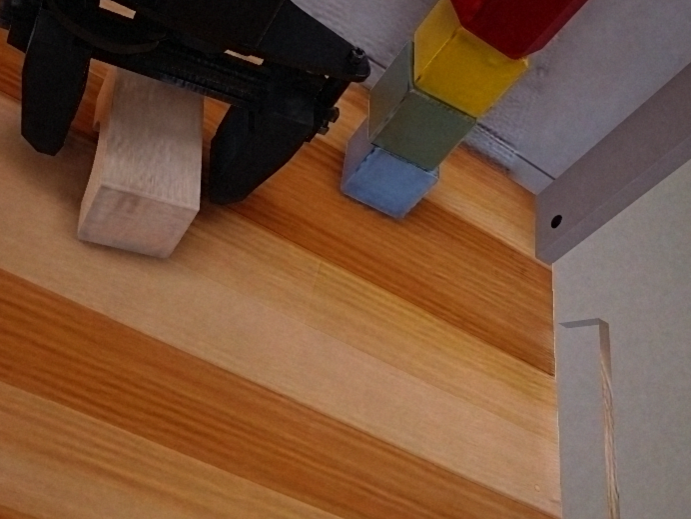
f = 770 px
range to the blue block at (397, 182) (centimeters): 30.3
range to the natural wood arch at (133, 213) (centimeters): 23.0
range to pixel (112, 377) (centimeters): 22.1
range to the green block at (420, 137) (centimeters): 28.4
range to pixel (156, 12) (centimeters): 19.8
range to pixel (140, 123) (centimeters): 23.7
